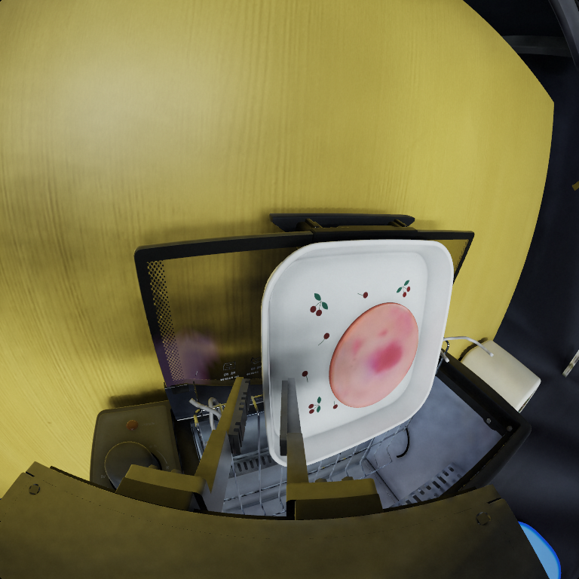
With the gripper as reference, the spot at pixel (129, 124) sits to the left.
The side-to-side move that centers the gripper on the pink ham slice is 76 mm to the right.
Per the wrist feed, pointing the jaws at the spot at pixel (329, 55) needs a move up.
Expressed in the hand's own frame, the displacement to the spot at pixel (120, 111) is 83 mm to the left, 154 mm up and 16 mm forward.
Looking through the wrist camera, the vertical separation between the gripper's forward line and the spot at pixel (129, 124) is 147 mm up.
